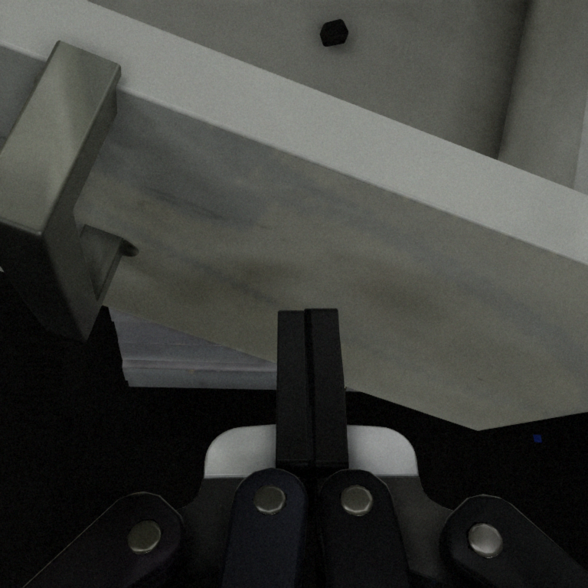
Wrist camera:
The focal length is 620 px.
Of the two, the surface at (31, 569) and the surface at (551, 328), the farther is the surface at (31, 569).
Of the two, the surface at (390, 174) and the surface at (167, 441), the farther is the surface at (167, 441).
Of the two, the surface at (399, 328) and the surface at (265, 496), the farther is the surface at (399, 328).
